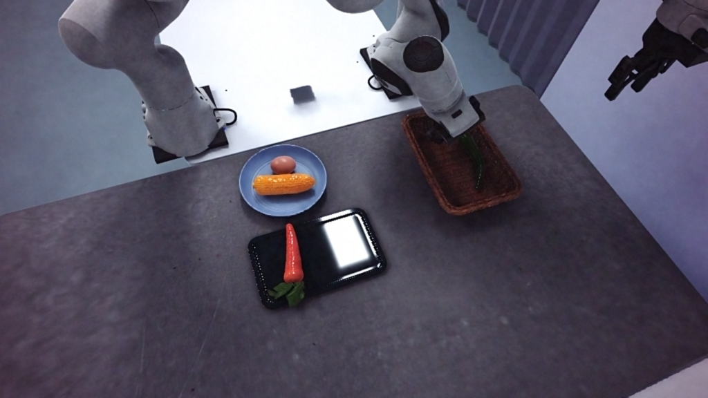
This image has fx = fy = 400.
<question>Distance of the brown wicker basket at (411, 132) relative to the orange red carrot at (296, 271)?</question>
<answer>Around 43.8 centimeters.</answer>
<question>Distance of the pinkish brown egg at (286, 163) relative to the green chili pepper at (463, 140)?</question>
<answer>Around 43.3 centimeters.</answer>
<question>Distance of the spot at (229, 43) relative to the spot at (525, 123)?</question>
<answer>Around 86.9 centimeters.</answer>
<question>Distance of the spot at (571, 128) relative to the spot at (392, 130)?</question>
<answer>Around 132.5 centimeters.</answer>
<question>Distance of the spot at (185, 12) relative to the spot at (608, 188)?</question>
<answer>Around 129.9 centimeters.</answer>
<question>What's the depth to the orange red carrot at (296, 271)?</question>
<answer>Around 79.8 centimeters.</answer>
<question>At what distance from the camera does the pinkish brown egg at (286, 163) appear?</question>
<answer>Around 92.5 centimeters.</answer>
